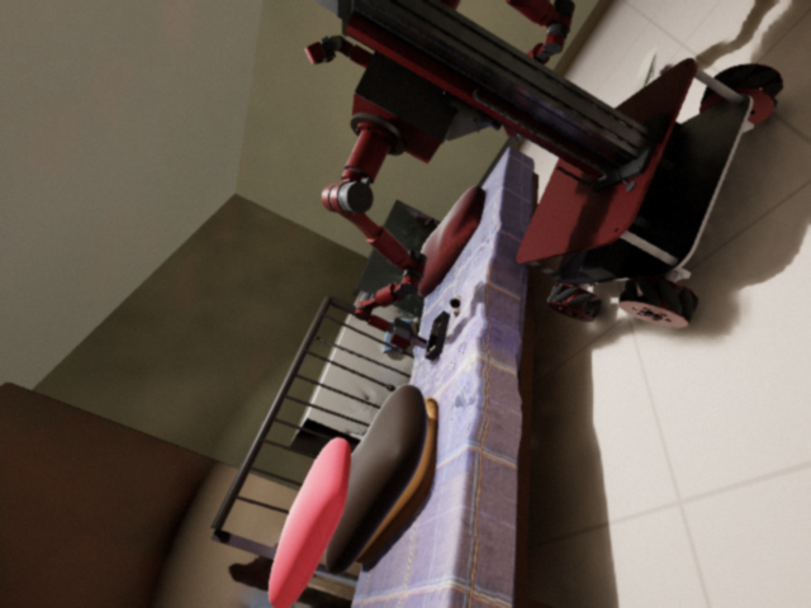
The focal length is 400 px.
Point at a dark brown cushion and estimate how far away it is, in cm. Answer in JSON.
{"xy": [376, 473], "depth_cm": 110.7}
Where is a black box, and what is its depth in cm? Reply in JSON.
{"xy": [445, 318], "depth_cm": 172.4}
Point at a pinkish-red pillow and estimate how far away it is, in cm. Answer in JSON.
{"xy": [318, 513], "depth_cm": 107.4}
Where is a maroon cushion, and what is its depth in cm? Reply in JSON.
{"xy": [458, 219], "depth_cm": 188.1}
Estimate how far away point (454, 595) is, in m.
0.83
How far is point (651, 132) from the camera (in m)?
1.00
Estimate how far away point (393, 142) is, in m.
1.15
